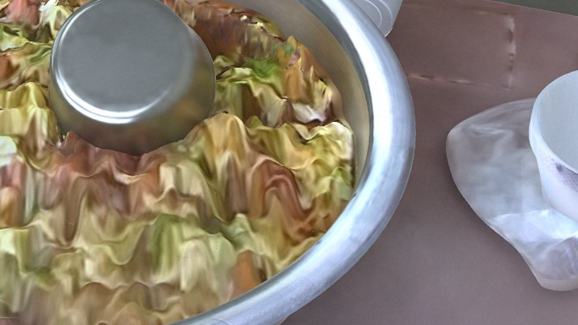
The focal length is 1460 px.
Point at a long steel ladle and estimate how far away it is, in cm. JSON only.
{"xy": [111, 90], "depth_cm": 107.9}
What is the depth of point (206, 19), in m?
1.246
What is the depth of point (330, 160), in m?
1.121
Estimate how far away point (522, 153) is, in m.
1.232
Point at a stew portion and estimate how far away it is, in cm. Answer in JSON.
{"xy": [314, 204], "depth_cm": 109.1}
